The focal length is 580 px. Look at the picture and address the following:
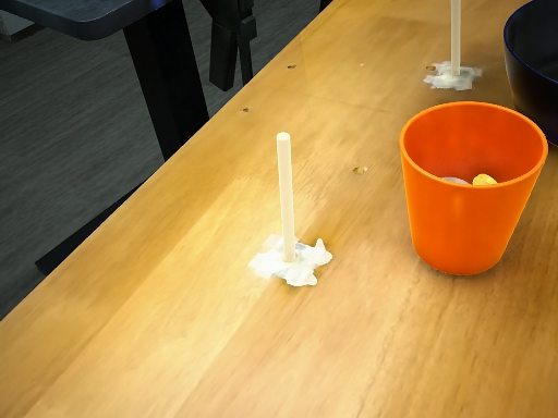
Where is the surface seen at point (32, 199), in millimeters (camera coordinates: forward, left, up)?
(1661, 712, 27)

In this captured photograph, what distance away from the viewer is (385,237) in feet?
1.258

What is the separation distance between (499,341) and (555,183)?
0.143 m

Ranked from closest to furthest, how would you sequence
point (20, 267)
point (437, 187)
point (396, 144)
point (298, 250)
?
point (437, 187)
point (298, 250)
point (396, 144)
point (20, 267)

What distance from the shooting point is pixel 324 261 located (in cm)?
37.4

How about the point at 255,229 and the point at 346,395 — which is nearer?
the point at 346,395

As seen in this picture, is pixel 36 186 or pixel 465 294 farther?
pixel 36 186

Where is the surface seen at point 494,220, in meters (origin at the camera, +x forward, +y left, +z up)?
(0.308, -0.115, -0.006)

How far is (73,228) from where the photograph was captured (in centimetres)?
155.2

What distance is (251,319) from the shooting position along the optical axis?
1.140 feet

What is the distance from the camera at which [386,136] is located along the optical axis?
46.3 cm

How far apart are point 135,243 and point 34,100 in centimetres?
189.0

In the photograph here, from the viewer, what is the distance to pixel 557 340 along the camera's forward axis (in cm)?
31.4

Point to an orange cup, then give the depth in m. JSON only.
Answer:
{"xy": [480, 142], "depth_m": 0.352}

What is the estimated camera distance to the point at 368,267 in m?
0.367

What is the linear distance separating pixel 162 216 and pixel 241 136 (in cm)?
10.5

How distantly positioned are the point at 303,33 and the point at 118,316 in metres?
0.375

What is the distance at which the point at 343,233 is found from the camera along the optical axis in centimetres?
39.1
